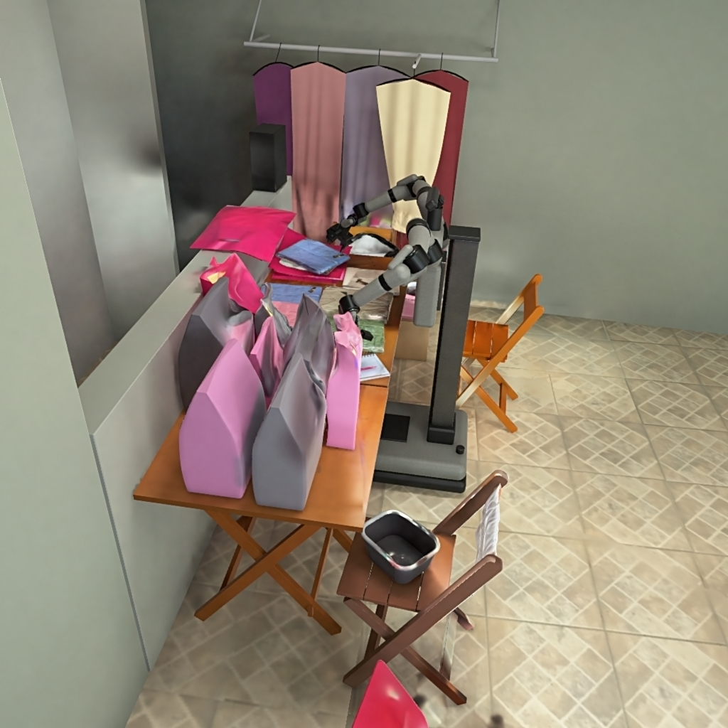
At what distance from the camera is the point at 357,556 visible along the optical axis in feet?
7.072

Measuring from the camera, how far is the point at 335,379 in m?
2.068

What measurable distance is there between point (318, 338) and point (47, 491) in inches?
35.73

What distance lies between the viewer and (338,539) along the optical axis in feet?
8.888

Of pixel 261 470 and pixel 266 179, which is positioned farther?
pixel 266 179

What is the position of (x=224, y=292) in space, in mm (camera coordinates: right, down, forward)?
(-479, -245, 2233)

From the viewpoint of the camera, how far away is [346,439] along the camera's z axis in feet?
6.990

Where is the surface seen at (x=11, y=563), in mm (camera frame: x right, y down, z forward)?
(-763, 432, 1411)

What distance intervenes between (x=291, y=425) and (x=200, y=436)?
0.905ft

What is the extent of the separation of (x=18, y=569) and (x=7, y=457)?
273mm

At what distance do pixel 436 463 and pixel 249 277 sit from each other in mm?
1206

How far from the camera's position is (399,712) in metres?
1.869

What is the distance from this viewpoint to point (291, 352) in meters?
2.034

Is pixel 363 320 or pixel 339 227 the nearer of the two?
pixel 363 320

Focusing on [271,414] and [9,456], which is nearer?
[9,456]

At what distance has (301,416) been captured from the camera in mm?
1832

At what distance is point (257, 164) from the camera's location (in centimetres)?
321.6

